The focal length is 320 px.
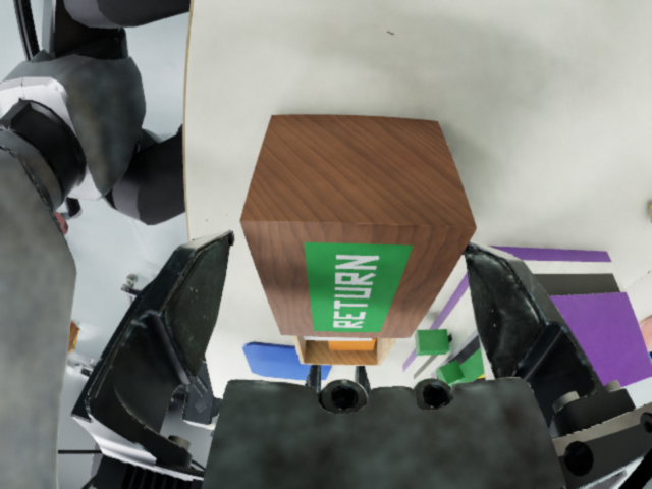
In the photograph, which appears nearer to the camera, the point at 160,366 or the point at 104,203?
the point at 160,366

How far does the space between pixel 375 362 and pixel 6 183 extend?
0.868ft

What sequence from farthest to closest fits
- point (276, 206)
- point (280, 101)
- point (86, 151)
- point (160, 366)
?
point (86, 151) → point (280, 101) → point (276, 206) → point (160, 366)

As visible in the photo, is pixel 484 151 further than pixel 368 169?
Yes

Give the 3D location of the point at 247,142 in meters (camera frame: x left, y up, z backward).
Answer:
(0.035, 0.046, -0.134)

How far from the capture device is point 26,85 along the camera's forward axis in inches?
5.31

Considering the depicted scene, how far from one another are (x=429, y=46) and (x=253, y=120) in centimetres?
7.7

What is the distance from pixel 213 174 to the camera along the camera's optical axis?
0.149m

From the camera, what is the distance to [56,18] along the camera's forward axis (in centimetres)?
13.1

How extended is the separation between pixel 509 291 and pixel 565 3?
0.363 feet

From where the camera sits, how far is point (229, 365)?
406mm

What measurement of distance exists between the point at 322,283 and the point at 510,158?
0.107 m

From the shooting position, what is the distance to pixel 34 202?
5.17 inches

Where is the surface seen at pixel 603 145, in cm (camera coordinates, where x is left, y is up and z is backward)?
(-14.4, 5.1, -11.6)

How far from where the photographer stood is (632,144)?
4.34 inches

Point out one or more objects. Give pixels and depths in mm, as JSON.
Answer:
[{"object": "box", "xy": [342, 212], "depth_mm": 87}]

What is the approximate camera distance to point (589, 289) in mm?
159

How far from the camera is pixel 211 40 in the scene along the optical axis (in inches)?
3.81
